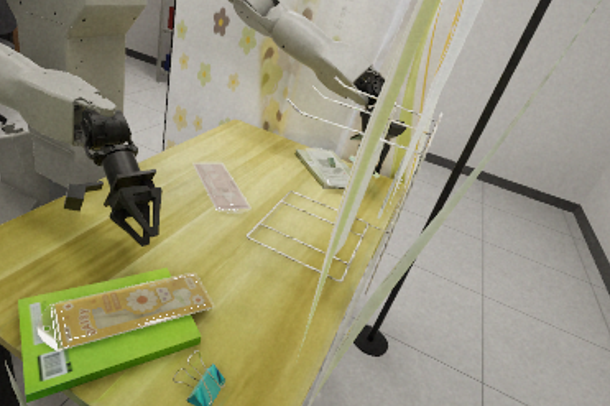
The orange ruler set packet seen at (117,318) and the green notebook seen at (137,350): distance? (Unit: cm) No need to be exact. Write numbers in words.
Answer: six centimetres
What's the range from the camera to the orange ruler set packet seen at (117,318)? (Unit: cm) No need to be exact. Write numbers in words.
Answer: fifty-seven centimetres
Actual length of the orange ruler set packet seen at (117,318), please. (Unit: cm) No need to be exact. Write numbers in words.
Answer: twenty-four centimetres
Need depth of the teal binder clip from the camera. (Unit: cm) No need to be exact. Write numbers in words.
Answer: fifty-one centimetres
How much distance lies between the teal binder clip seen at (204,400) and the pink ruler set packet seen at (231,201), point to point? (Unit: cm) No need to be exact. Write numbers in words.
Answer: forty-nine centimetres
